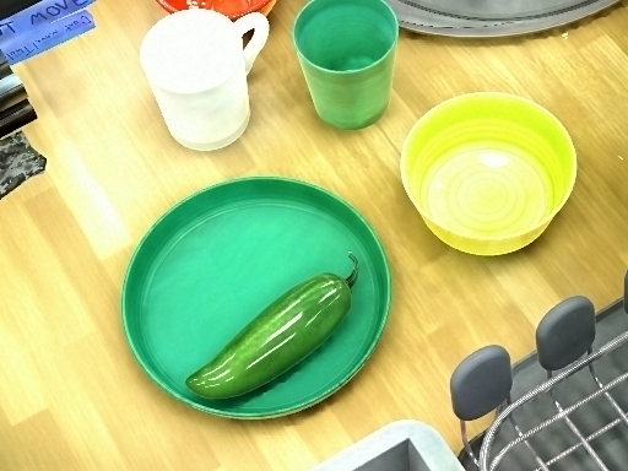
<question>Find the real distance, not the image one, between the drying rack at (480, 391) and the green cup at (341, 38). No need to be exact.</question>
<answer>0.34 m</answer>
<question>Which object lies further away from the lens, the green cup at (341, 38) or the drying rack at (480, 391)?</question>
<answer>The green cup</answer>
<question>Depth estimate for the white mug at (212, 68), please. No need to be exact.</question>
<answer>1.04 m</answer>
